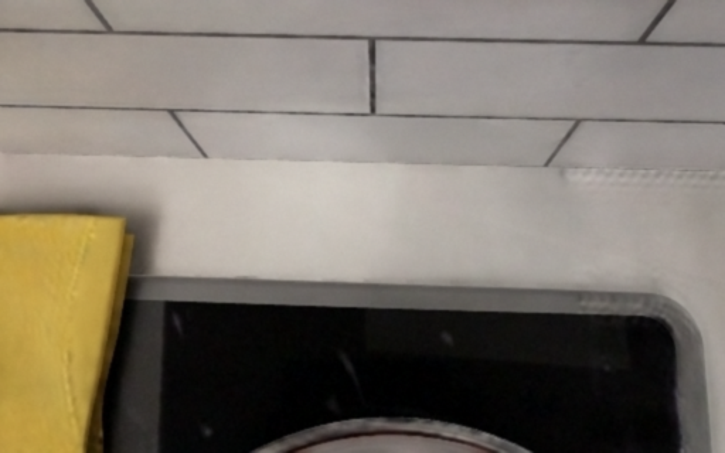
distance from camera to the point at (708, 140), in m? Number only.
0.174

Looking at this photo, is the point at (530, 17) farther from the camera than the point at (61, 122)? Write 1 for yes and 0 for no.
0

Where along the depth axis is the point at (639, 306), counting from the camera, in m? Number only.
0.184

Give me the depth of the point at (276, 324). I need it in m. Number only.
0.185

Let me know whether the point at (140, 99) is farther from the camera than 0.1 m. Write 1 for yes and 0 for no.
1

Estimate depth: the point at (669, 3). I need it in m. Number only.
0.113

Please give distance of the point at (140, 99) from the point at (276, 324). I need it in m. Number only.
0.068

